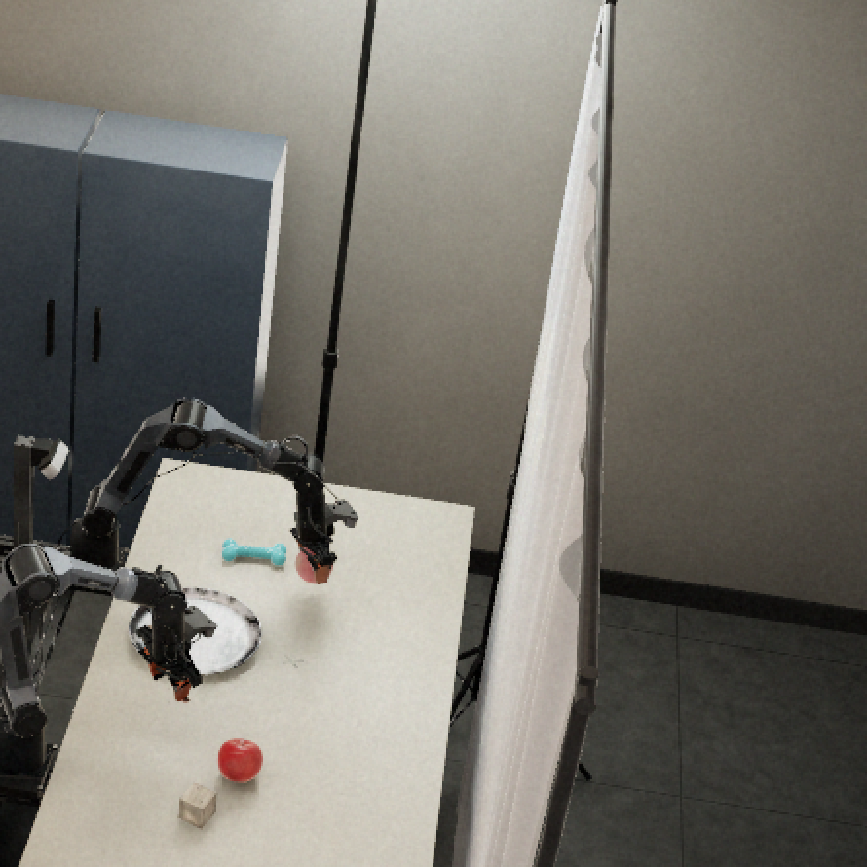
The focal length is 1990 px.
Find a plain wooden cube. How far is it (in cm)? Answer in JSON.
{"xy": [195, 799], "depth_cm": 345.4}
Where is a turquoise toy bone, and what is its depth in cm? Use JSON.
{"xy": [230, 544], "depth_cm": 408.8}
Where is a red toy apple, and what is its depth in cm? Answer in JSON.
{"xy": [236, 753], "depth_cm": 352.2}
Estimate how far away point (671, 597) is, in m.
5.333
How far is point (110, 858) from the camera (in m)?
3.387
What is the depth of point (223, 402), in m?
4.863
